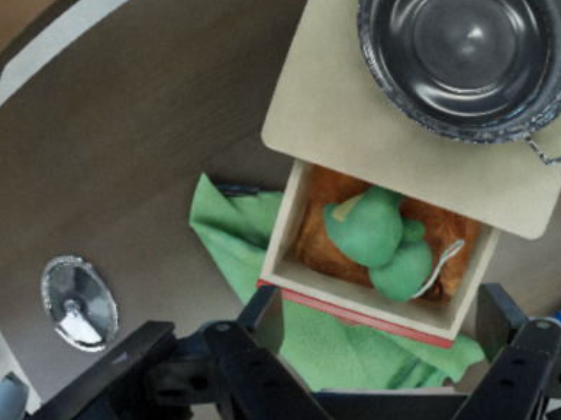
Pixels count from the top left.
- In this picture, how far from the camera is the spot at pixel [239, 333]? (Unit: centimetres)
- 10.8 cm
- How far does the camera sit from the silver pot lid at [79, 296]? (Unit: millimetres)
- 371 mm
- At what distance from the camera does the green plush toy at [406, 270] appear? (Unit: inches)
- 8.2 in
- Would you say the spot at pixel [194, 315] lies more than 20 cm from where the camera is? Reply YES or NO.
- YES
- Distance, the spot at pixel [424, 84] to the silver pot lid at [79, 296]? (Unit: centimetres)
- 35.2 cm
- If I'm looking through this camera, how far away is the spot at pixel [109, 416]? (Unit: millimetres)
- 72 mm
